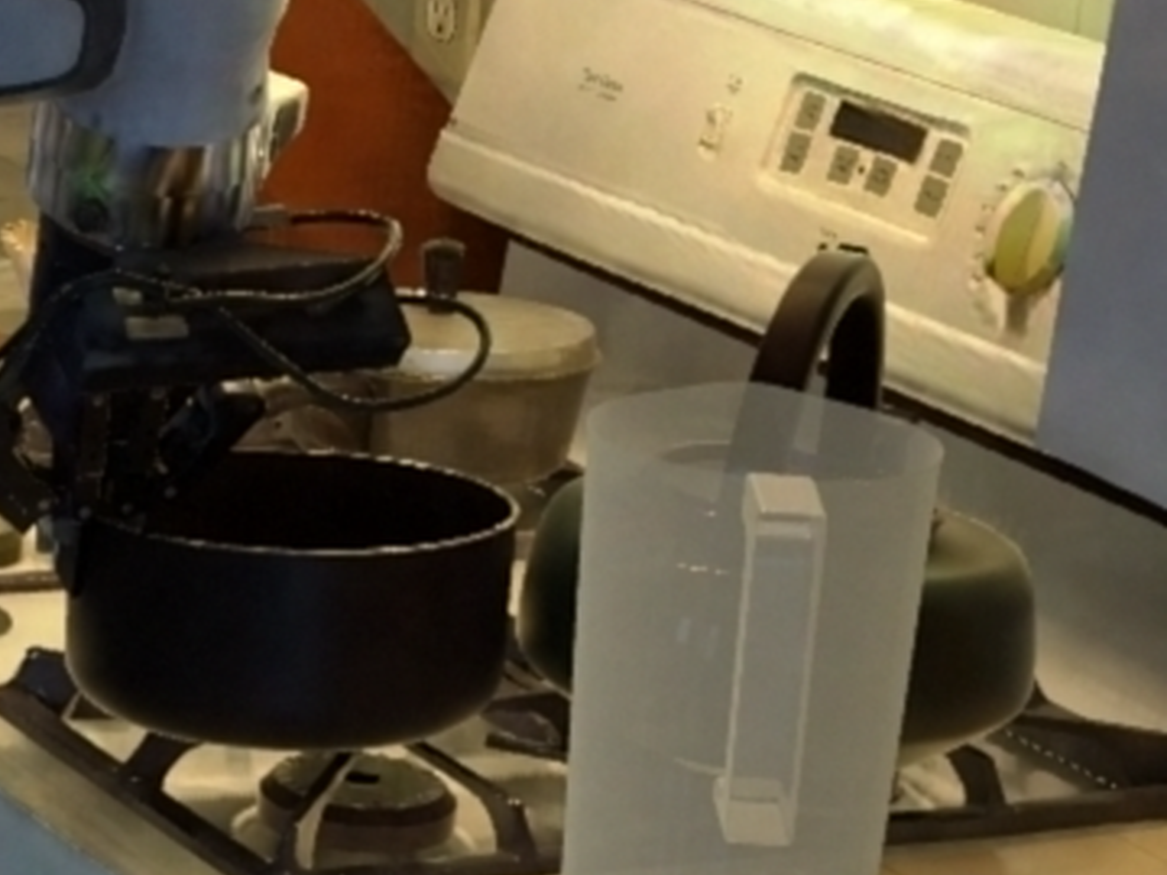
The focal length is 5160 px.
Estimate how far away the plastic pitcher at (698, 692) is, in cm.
186.1
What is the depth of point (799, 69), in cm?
249.3
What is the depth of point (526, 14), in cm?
270.2
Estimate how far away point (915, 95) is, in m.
2.413
